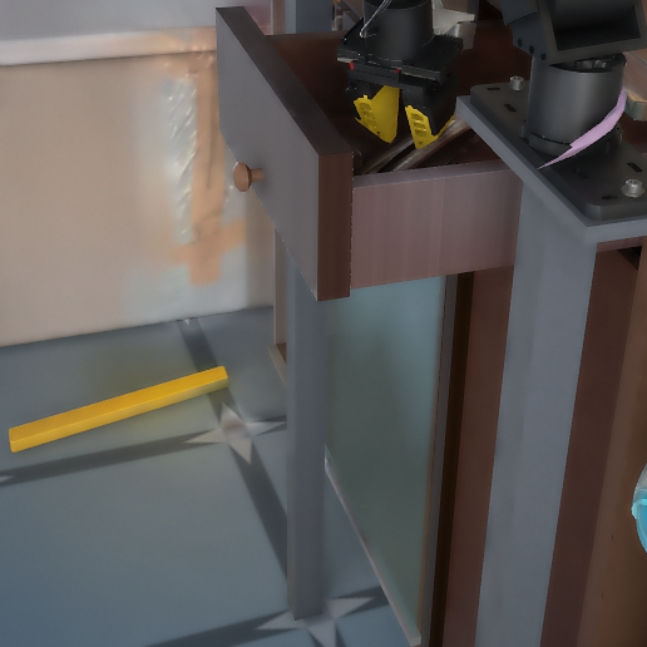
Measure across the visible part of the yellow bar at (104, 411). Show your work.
Physical size ≈ 39.5 cm
Endpoints: (10, 441), (226, 374)
Apparent size = sqrt((226 - 10)^2 + (441 - 374)^2) = 226 px
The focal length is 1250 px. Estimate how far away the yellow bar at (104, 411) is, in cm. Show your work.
Distance from the camera = focal length * physical size / apparent size = 1250 * 39.5 / 226 = 218.5 cm
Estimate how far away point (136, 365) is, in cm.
236.2
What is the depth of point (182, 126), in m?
2.29
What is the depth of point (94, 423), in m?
2.19
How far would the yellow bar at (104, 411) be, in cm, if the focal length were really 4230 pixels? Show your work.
Distance from the camera = focal length * physical size / apparent size = 4230 * 39.5 / 226 = 739.3 cm
